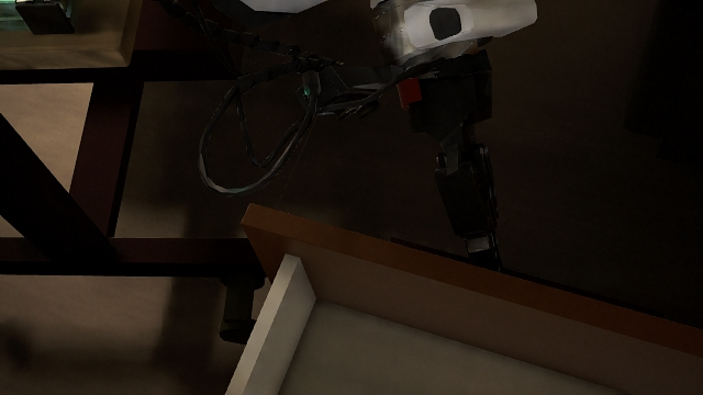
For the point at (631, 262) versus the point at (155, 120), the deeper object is the point at (155, 120).
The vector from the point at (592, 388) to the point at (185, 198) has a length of one hundred nine centimetres.
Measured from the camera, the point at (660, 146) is one hundred fifty-three centimetres away.
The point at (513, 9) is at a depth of sixty-three centimetres.
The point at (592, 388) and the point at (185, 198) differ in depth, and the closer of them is the point at (592, 388).
